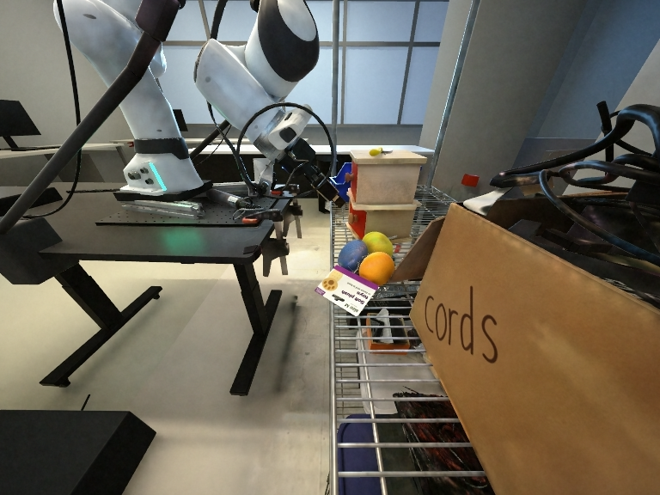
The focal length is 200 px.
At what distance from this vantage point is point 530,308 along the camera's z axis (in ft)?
0.486

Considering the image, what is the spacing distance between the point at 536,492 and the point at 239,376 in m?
0.950

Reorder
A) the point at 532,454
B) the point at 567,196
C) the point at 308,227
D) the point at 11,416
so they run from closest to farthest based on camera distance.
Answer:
the point at 532,454
the point at 567,196
the point at 11,416
the point at 308,227

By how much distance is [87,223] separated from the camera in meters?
0.567

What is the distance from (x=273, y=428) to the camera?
766 millimetres

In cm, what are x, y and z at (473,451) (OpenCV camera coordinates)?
(21.3, 30.3, 29.6)

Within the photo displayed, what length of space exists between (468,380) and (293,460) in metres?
0.822

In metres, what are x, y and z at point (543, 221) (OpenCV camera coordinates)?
(0.272, -0.033, 0.254)

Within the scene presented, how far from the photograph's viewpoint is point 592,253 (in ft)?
0.658

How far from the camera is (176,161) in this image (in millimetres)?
579

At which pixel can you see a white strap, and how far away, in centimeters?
(475, 205), 20.5 centimeters

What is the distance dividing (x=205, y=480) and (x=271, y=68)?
1.153 meters

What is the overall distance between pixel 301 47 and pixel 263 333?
1.050 m

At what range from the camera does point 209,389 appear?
877 mm

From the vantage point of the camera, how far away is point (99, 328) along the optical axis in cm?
113.7

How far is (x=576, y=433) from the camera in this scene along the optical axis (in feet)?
0.402

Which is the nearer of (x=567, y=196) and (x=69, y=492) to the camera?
(x=567, y=196)

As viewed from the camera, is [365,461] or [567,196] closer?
[567,196]

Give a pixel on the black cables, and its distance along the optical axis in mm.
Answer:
(650, 111), 119 mm

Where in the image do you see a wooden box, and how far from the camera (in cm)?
(378, 192), 44.8 cm
